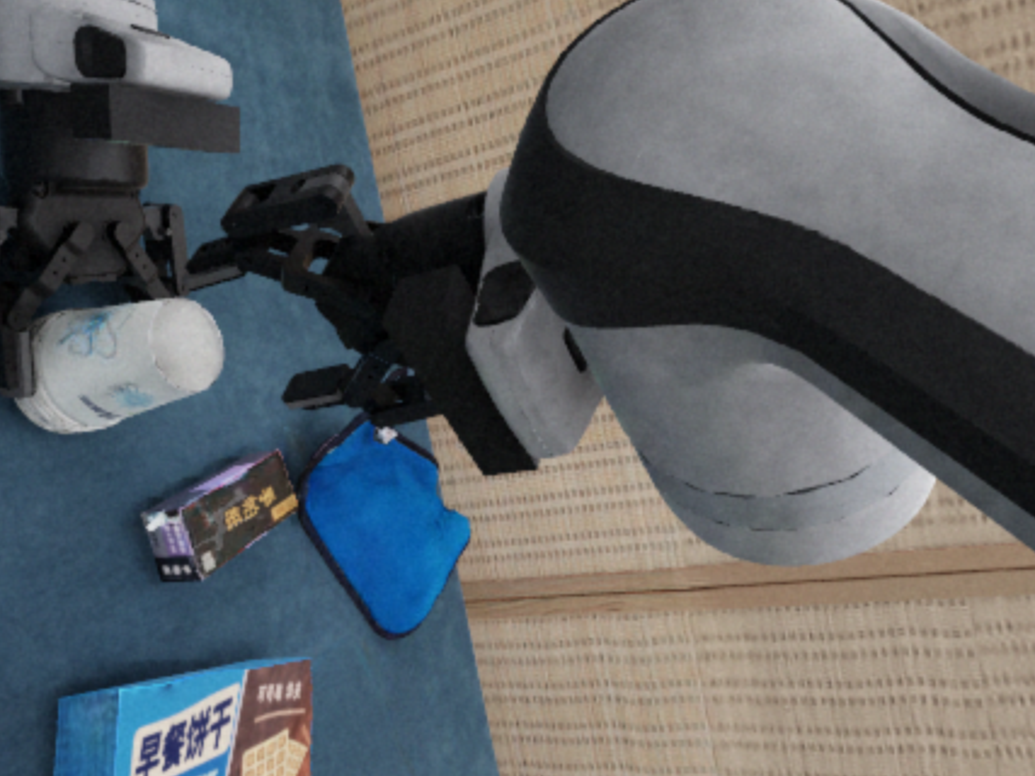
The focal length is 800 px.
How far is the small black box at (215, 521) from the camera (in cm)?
58.2
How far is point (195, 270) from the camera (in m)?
0.384
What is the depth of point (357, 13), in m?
1.162
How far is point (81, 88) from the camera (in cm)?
37.5
